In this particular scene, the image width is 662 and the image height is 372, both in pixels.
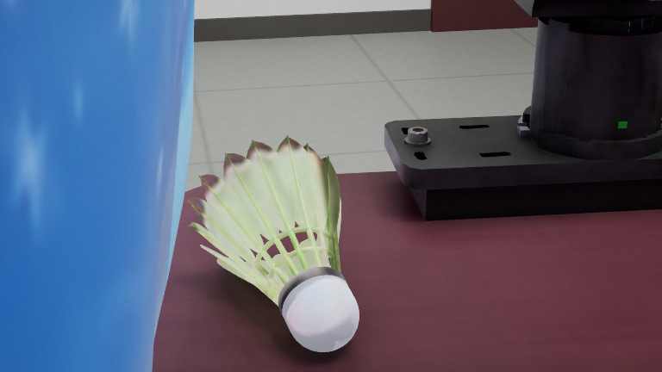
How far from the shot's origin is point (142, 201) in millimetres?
237

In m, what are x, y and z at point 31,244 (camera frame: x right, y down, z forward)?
(-0.049, 0.009, 0.169)

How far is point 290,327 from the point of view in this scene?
1.218ft

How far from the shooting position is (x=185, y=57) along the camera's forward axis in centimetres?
35.3

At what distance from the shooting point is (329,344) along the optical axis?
0.37 m

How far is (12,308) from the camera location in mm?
162

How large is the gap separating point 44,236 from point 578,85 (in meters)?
0.34

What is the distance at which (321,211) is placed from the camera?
1.313 ft

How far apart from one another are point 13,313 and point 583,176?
0.36 metres

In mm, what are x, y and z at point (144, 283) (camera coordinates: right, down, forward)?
(-43, 22, 238)

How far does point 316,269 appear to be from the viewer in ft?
1.23

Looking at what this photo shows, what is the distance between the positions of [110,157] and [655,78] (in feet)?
1.09

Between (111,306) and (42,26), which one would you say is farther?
(111,306)

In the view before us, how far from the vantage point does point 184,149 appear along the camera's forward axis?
0.38 meters

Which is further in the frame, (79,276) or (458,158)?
(458,158)

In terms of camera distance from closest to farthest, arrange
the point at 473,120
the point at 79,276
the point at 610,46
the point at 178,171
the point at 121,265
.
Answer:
the point at 79,276
the point at 121,265
the point at 178,171
the point at 610,46
the point at 473,120

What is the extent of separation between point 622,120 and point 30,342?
0.36 metres
